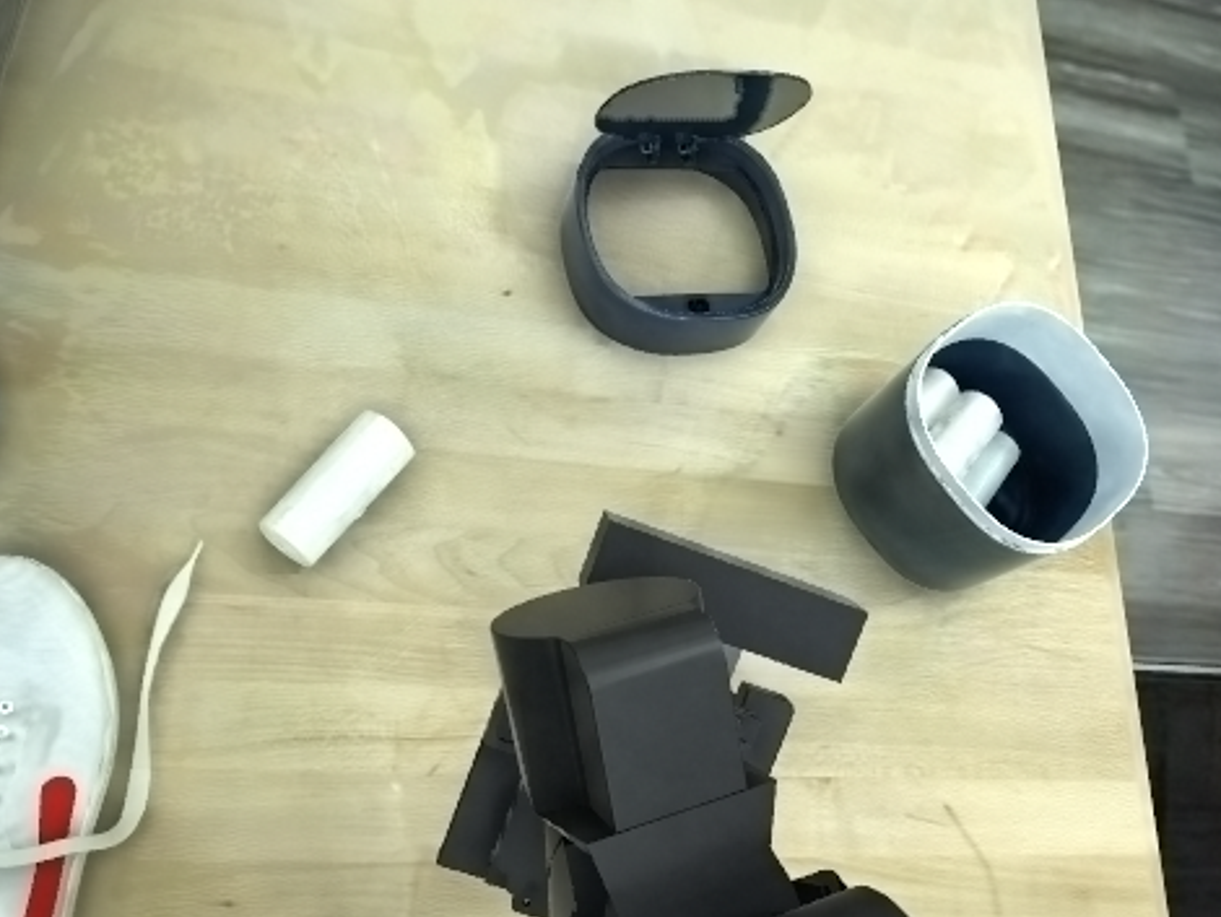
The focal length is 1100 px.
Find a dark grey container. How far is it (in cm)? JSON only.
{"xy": [879, 489], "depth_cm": 61.2}
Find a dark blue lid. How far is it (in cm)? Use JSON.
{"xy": [653, 136], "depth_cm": 64.1}
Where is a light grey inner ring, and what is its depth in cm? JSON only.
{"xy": [1131, 455], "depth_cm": 61.1}
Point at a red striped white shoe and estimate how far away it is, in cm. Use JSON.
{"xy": [11, 658], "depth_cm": 47.0}
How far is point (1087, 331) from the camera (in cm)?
190.7
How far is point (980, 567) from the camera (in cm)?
60.2
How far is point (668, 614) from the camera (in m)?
0.271
